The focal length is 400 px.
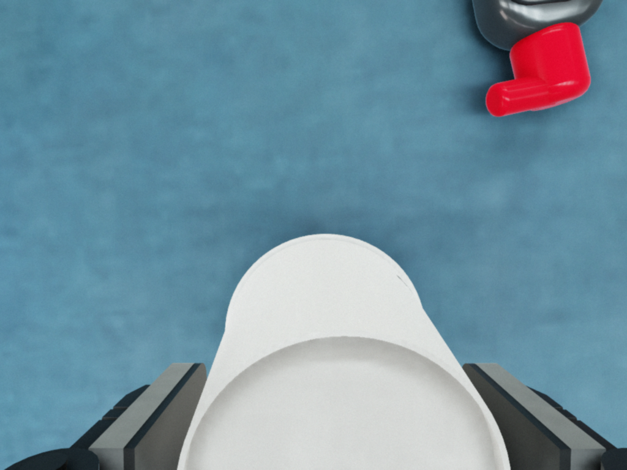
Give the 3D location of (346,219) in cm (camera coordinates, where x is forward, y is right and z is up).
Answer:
(19.3, 1.6, 0.7)

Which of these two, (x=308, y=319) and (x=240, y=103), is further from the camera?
(x=240, y=103)

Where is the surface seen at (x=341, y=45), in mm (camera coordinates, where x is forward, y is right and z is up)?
(190, 13, 89)

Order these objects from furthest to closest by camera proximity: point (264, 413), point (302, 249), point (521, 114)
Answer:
point (521, 114), point (302, 249), point (264, 413)

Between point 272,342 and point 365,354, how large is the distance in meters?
0.016

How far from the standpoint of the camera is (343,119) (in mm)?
191

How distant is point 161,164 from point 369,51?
11.2 cm

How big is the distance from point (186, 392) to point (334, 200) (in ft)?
0.418

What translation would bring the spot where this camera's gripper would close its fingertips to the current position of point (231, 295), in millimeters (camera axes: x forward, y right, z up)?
(103, -45, 10)

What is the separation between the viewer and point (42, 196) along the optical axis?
195 mm

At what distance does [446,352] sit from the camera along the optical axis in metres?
0.071

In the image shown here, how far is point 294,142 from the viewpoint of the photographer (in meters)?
0.192

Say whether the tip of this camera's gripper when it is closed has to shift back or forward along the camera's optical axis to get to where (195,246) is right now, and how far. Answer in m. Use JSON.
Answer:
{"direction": "forward", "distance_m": 0.102}

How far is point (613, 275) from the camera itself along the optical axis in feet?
0.631

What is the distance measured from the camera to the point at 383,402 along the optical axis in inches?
2.67

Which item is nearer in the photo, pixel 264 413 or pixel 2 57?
pixel 264 413

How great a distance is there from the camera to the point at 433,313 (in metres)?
0.195

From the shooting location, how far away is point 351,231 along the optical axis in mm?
193

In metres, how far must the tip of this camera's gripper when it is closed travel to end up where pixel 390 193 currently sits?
0.120

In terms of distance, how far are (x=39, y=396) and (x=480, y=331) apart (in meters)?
0.219

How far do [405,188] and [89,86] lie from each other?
0.159 meters

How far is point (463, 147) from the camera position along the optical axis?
0.191 metres

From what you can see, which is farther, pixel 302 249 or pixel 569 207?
pixel 569 207

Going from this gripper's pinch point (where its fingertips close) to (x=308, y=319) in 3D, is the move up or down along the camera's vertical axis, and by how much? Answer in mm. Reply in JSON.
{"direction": "up", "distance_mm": 25}

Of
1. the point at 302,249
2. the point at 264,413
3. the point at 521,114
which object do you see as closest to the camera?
the point at 264,413

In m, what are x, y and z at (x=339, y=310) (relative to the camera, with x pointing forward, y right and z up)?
(0.071, 0.005, -0.013)

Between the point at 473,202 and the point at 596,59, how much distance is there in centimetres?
8.7
